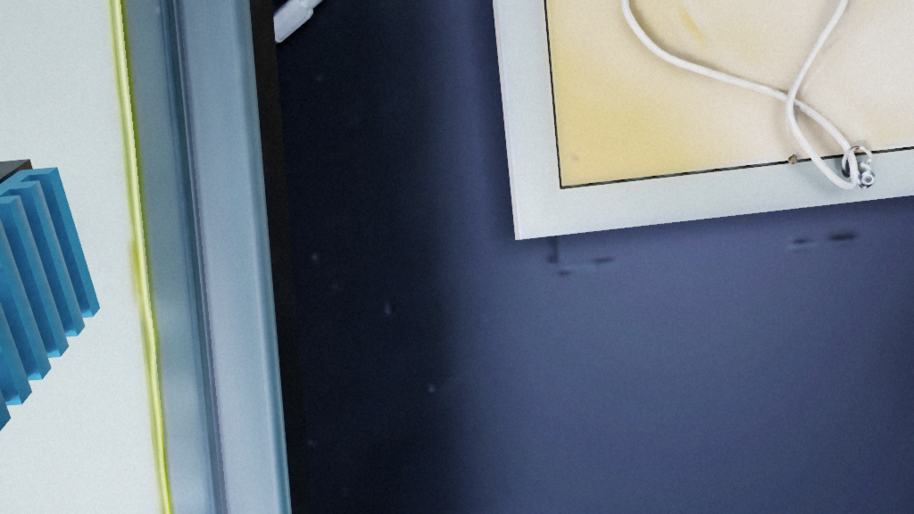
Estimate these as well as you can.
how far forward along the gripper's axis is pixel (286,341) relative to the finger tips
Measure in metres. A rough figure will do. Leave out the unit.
0.18
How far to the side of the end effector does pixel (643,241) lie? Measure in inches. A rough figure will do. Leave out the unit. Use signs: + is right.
3
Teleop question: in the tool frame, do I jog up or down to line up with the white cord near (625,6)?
down
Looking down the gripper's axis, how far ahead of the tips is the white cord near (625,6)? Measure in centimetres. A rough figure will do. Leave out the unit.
27
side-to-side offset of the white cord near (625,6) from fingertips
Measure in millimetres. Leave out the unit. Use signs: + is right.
61
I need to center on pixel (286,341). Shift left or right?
left
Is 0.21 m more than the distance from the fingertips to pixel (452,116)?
no
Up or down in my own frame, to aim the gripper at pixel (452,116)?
down
